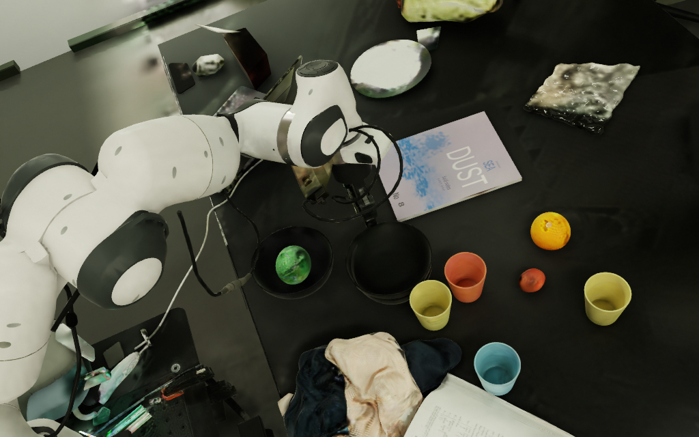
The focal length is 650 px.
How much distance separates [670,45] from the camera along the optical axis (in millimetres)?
1536

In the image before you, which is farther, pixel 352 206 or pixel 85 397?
pixel 352 206

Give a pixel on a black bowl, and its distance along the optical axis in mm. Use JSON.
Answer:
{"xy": [390, 245], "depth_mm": 1335}

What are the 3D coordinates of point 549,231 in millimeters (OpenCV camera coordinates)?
(387, 26, 1256)

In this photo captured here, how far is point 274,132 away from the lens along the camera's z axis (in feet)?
3.35

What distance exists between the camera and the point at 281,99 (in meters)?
1.51

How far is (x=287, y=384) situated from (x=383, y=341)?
0.22 metres

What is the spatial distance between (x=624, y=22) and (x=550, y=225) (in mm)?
671

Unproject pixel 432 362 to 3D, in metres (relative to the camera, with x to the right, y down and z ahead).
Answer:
(0.150, 0.261, 1.177)

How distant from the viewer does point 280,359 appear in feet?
4.18

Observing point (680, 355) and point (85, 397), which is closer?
point (680, 355)

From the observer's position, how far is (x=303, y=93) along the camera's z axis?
102.2 cm

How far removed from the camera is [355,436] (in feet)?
3.63

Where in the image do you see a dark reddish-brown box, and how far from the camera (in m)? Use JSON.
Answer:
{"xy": [256, 60], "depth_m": 1.669}

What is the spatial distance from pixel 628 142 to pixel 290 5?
1.02m

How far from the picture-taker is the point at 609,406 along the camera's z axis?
1.11 m

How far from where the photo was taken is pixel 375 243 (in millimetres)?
1332

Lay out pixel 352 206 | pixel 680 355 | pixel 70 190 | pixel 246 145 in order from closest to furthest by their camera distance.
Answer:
pixel 70 190, pixel 246 145, pixel 680 355, pixel 352 206

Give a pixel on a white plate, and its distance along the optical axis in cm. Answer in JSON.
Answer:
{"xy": [381, 78], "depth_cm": 165.2}

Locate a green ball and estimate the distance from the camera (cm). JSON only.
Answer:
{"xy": [296, 270], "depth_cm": 130.1}

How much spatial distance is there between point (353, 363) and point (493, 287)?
33.0 centimetres
